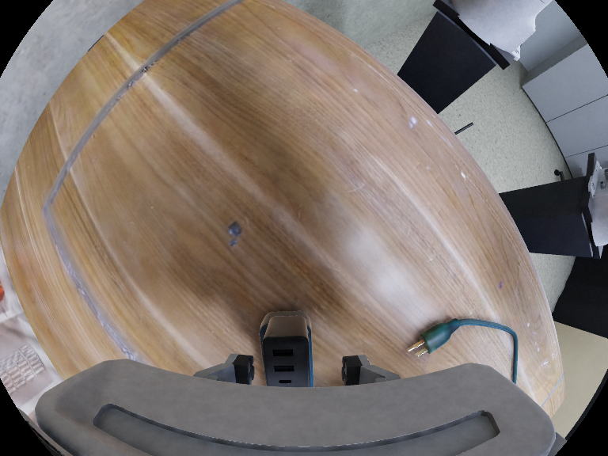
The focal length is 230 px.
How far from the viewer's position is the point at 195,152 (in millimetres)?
216

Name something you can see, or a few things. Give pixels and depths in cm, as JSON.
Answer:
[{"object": "black plug adapter", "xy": [286, 370], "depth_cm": 13.2}]

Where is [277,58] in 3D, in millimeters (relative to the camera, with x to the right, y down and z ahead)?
(-31, -197, 221)

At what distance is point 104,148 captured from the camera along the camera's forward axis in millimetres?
213

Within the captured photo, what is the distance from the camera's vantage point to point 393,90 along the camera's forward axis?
224 mm

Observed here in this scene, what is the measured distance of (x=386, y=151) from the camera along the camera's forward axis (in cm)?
22.2

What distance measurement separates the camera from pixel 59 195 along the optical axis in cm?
20.9

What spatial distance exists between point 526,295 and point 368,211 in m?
0.295

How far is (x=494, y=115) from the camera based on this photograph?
44.96 inches

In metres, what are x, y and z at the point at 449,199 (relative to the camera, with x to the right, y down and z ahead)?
(0.161, -0.031, 0.223)

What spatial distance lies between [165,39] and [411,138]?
0.365 metres

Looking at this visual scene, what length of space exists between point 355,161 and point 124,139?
0.276 m

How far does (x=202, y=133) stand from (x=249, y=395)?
0.235m

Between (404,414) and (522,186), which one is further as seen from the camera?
(522,186)

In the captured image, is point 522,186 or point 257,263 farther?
point 522,186

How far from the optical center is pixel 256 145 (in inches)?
8.59

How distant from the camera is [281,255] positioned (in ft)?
0.711

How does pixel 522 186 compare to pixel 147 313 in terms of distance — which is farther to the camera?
pixel 522 186
